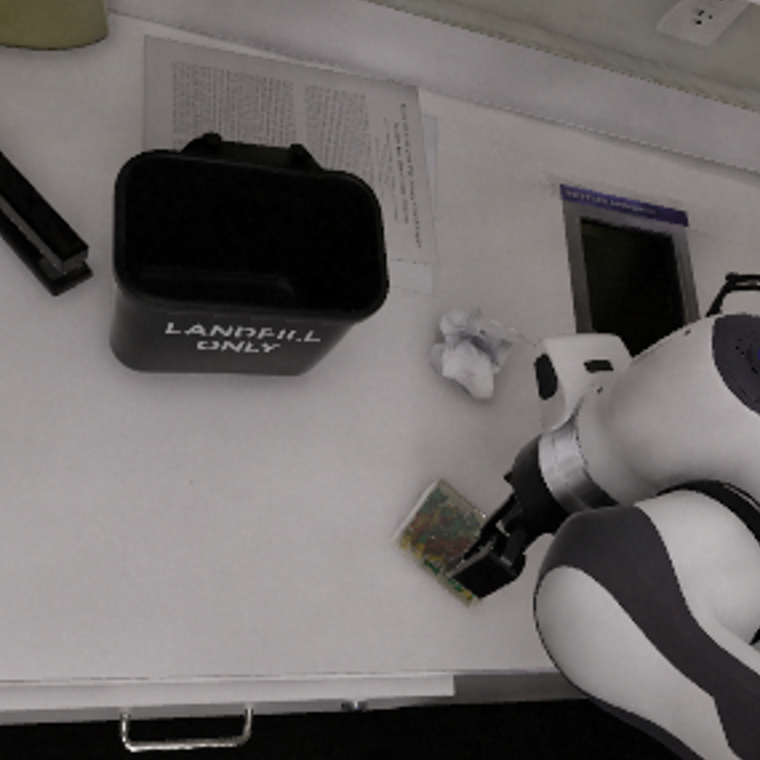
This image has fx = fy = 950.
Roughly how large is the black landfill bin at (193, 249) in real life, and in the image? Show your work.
Actual size ≈ 19.2 cm
Edges: (112, 250), (386, 258)
Size in the image = √((386 − 112)² + (258 − 250)²) = 274 px
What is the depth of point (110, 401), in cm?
75.2
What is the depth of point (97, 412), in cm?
74.4
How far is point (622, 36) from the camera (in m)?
1.02
